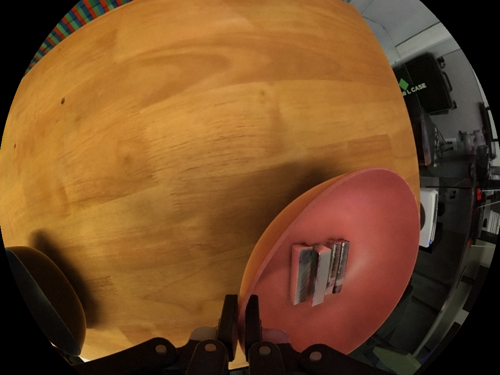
In the wrist camera view, aligning the jaws with the short bar at 344,248 takes a move of 9.2 cm right and 1.4 cm up.
